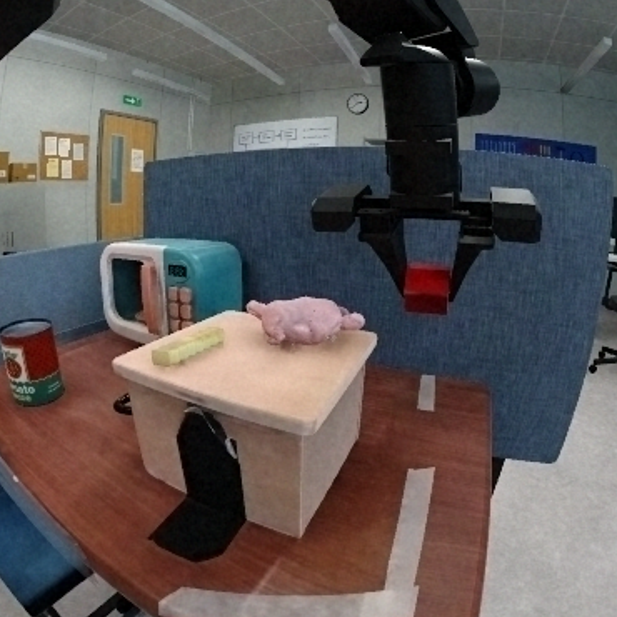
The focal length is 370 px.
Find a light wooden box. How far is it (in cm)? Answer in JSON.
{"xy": [297, 409], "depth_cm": 18.6}
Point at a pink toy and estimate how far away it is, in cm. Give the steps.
Pixel: (321, 321)
Edge pixels: (261, 323), (363, 317)
Span in pixels = √((363 - 261)² + (323 - 317)²) = 102 px
Actual span ≈ 7.6 cm
Distance from the camera = focal length · actual span / span in pixels = 370 · 7.6 / 102 = 27.6 cm
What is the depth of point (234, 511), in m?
0.222
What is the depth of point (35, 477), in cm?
21.9
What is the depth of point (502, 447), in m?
0.445
